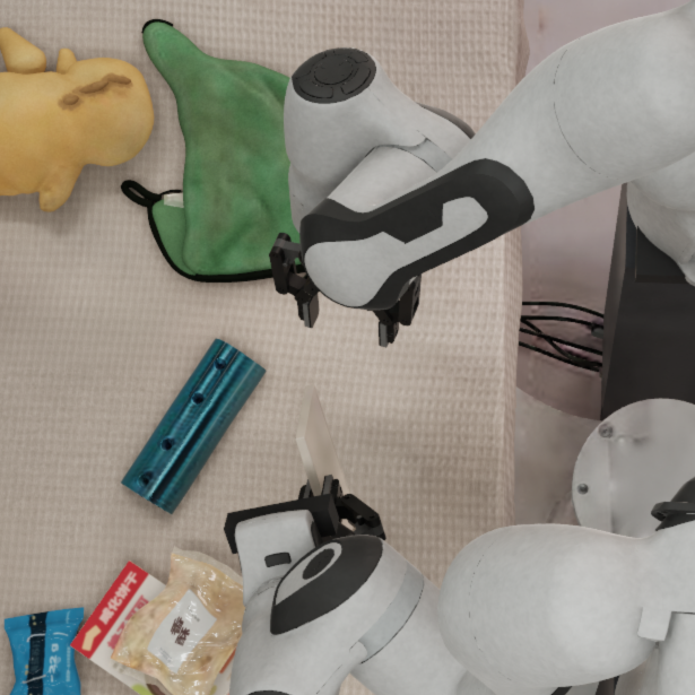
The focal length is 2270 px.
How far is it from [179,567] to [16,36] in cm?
58.5

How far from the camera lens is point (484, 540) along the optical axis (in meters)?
1.551

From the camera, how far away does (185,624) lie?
82.47 inches

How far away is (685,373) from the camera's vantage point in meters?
2.649

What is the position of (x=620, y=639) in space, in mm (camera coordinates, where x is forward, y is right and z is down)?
(1446, 174, 185)

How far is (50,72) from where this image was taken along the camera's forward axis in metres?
2.256

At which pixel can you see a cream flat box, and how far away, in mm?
[324, 453], 2062 mm

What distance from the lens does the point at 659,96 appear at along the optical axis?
60.71 inches

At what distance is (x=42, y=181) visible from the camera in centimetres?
224.8

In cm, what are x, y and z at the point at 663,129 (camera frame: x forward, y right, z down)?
(155.5, 21.6, -14.9)

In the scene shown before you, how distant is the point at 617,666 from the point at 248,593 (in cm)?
47.4

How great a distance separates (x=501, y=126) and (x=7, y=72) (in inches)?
29.82

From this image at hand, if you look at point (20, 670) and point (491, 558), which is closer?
point (491, 558)

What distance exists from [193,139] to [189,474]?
34.2cm

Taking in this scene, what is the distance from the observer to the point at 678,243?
85.39 inches

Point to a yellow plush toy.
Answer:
(86,116)

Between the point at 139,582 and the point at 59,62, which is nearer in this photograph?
the point at 139,582

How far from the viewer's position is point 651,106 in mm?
1547

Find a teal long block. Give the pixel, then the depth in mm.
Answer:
(197,399), 2224 mm

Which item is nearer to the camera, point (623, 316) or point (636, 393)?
point (623, 316)
